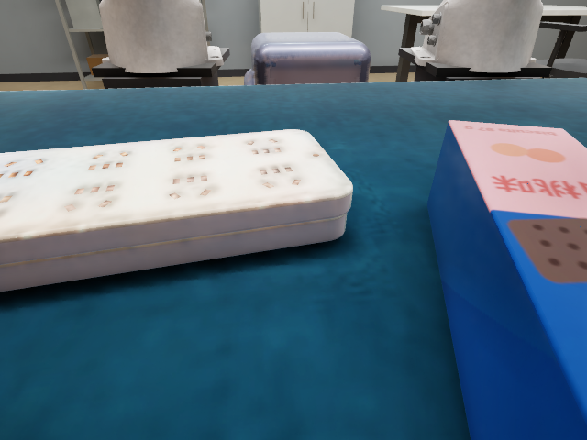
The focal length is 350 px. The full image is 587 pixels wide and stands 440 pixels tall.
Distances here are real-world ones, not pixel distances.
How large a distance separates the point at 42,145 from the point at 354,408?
0.306 meters

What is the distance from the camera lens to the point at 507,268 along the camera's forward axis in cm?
8.8

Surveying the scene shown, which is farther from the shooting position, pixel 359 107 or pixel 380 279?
pixel 359 107

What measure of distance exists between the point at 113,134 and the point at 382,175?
0.762ft

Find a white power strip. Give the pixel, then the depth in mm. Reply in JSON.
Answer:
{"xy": [166, 225], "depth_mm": 143}

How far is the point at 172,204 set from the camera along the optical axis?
0.487 ft

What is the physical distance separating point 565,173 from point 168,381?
0.156 meters

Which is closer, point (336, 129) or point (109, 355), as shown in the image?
point (109, 355)

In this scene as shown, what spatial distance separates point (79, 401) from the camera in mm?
107

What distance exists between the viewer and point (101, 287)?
148 mm

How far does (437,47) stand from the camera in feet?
1.737

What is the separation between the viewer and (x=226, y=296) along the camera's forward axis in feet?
0.471

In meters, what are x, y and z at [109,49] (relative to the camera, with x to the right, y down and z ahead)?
(-0.274, -0.253, 0.515)

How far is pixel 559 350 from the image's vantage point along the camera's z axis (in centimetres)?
6.4

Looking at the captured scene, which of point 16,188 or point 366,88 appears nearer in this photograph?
point 16,188

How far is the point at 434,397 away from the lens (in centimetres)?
10.8

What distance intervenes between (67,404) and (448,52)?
60.0cm

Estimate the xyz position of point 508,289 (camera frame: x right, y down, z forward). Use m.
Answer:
(0.054, 0.017, 0.086)
